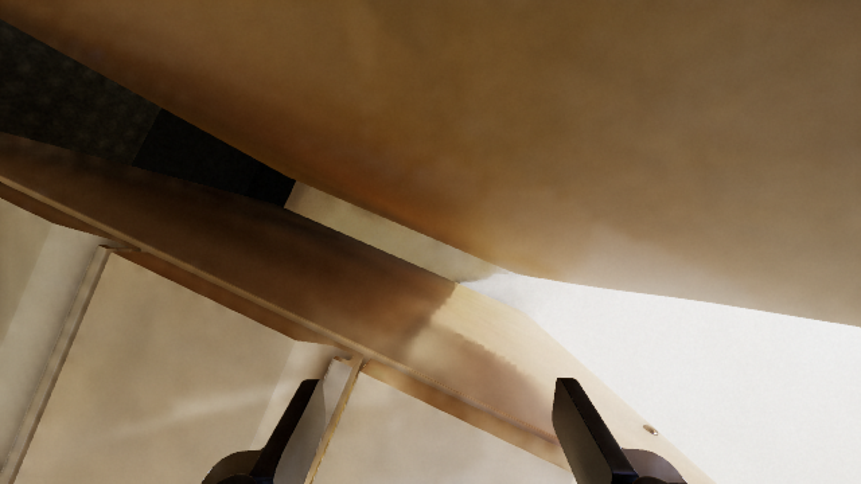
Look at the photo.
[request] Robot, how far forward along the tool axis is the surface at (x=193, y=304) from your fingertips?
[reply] Close to 31 millimetres.
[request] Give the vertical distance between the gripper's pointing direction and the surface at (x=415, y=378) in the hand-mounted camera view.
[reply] Move 24 millimetres down.
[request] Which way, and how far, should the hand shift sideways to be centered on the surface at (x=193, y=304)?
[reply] Close to 123 millimetres left.
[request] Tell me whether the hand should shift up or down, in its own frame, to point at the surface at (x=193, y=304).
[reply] Move the gripper up.
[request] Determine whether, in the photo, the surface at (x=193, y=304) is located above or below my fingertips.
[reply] In the photo, the surface at (x=193, y=304) is above the fingertips.
